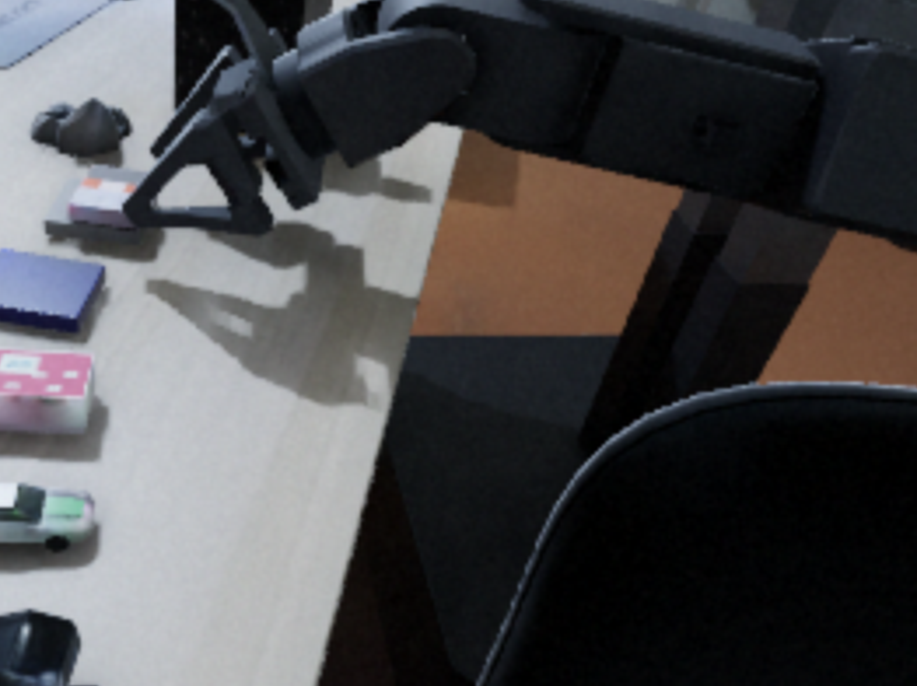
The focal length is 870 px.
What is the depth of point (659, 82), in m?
0.425
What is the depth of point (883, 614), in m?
0.377
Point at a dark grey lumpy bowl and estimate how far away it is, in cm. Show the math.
Position in the image: (110, 127)
Edges: (31, 127), (133, 127)
Span in the image = 133 - 31 = 102 px
True span ~ 6.6 cm
Depth = focal length * true span / span in the image = 870 * 6.6 / 102 = 56.3 cm
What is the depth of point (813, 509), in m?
0.345
